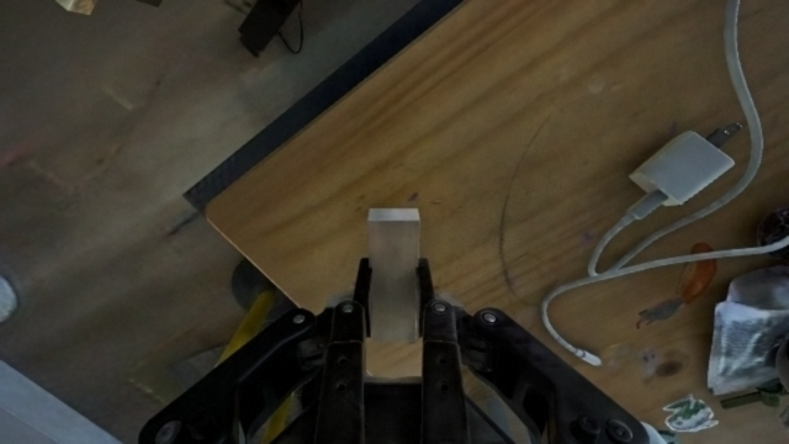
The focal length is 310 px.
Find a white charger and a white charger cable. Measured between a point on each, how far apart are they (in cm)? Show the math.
White charger: at (700, 158), depth ≈ 15.6 cm
White charger cable: at (757, 139), depth ≈ 14.9 cm
Difference in the image plane ≈ 2.1 cm
Depth difference = 15.6 − 14.9 = 0.7 cm
Distance = √(difference in the image plane² + depth difference²) = √(2.1² + 0.7²) = 2.2 cm
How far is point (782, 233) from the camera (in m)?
0.190
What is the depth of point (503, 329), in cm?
11.5
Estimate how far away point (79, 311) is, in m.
1.387
